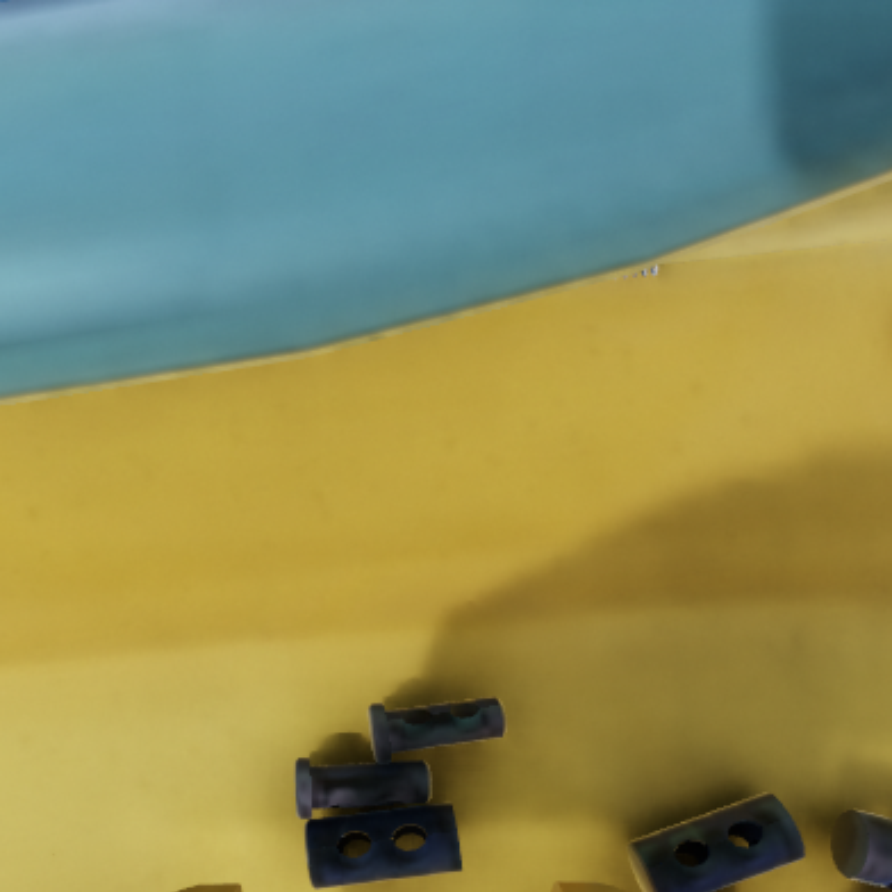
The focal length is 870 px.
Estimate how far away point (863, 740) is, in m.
0.110
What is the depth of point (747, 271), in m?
0.123
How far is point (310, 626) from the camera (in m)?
0.116
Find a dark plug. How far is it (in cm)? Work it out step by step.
Pixel: (374, 779)
Edges: (296, 788), (432, 788)
Size in pixels = 432 - 296 = 136 px
Physical size ~ 1.7 cm
Depth = focal length * physical size / size in pixels = 870 * 1.7 / 136 = 10.9 cm
